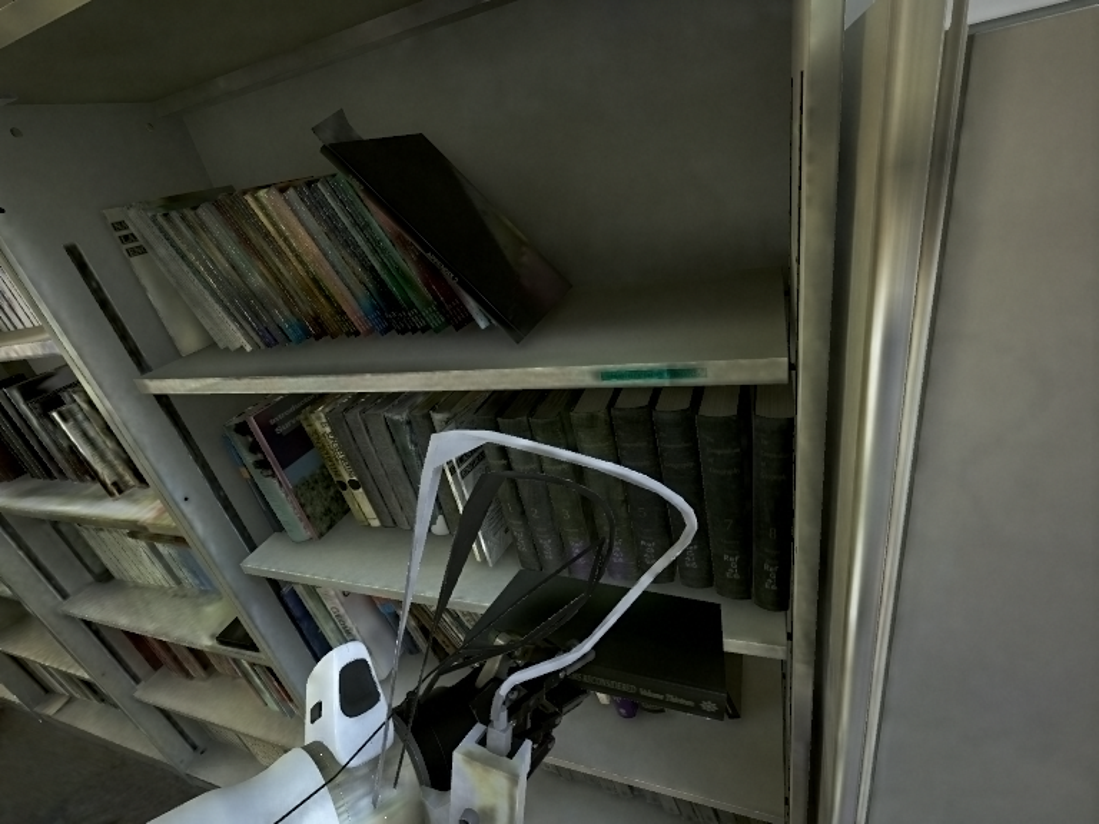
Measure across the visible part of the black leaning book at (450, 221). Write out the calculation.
Real size ≈ 35.6 cm
Edges: (337, 111), (546, 313)
Size in the image = √((546 − 337)² + (313 − 111)²) = 291 px
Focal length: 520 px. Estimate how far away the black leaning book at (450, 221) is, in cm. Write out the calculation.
Depth = focal length × real size / size in the image = 520 × 35.6 / 291 = 63.6 cm
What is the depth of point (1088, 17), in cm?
22.4
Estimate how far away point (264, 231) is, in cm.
75.5
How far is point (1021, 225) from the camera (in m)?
0.264
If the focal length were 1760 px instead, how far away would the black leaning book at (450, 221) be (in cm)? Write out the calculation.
Depth = focal length × real size / size in the image = 1760 × 35.6 / 291 = 215.3 cm
